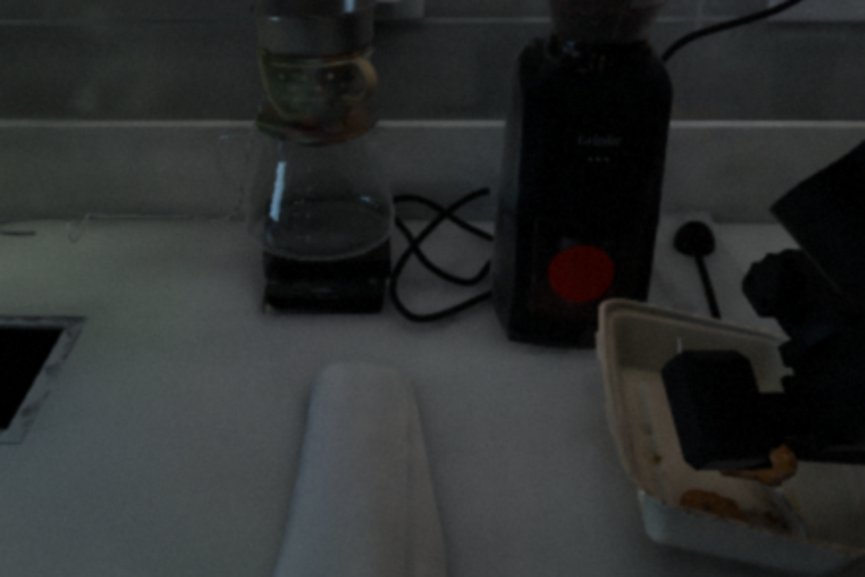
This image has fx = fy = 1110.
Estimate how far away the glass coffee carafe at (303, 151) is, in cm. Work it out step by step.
True size: about 15.6 cm
Edges: (213, 160), (375, 144)
Size in pixels = sqrt((375 - 213)^2 + (160 - 144)^2) = 163 px
Depth = focal length * true size / size in pixels = 1110 * 15.6 / 163 = 106.2 cm
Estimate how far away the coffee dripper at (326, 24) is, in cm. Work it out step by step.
True size: about 9.8 cm
Edges: (257, 24), (372, 24)
Size in pixels = 372 - 257 = 115 px
Depth = focal length * true size / size in pixels = 1110 * 9.8 / 115 = 94.6 cm
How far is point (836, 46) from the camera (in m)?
1.052
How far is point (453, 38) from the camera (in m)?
1.073
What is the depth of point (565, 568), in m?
0.683
